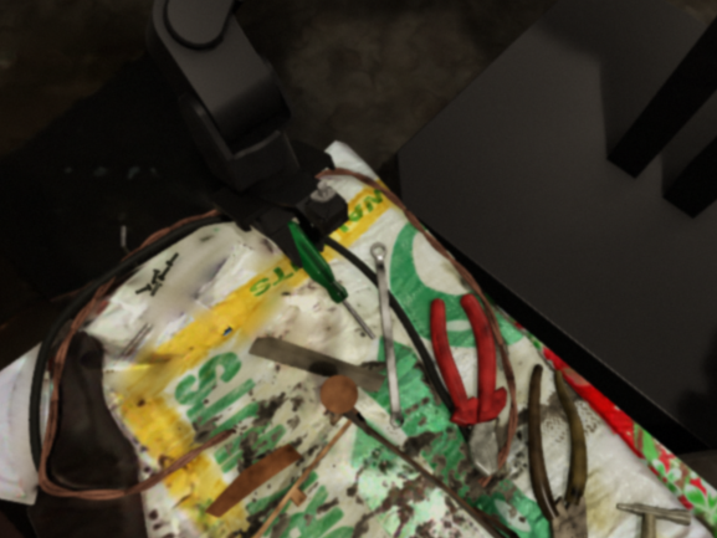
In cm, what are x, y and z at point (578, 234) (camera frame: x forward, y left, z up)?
(78.6, -30.1, 4.8)

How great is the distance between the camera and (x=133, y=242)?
3.311 feet

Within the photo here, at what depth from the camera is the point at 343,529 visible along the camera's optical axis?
1.727 ft

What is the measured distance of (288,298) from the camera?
0.611 m

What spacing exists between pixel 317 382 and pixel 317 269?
11.5 centimetres

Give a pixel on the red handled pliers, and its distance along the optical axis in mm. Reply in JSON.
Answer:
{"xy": [481, 434], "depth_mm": 546}

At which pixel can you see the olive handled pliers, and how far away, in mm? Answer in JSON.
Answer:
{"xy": [567, 526], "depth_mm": 523}

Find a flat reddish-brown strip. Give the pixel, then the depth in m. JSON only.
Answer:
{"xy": [231, 495], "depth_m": 0.525}

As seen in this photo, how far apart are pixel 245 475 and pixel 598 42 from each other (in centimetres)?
83.8

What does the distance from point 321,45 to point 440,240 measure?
634mm

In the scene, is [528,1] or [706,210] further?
[528,1]

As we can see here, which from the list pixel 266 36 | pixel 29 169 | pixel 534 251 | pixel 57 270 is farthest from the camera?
pixel 266 36

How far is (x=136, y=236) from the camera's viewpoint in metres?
1.014

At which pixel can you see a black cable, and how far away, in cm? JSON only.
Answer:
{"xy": [73, 305], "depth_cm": 58.5}

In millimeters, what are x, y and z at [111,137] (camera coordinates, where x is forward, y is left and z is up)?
(1093, 476, 253)

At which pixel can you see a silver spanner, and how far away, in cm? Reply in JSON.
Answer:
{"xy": [385, 324], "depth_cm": 59.2}

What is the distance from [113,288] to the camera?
1.993ft

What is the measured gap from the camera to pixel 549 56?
2.978 ft

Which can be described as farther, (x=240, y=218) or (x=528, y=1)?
(x=528, y=1)

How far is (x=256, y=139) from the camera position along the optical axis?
1.502ft

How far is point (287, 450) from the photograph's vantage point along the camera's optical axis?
54.8 centimetres

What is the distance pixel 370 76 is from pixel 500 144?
0.443 meters

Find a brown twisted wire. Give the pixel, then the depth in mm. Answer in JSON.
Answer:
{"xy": [191, 455], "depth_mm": 541}
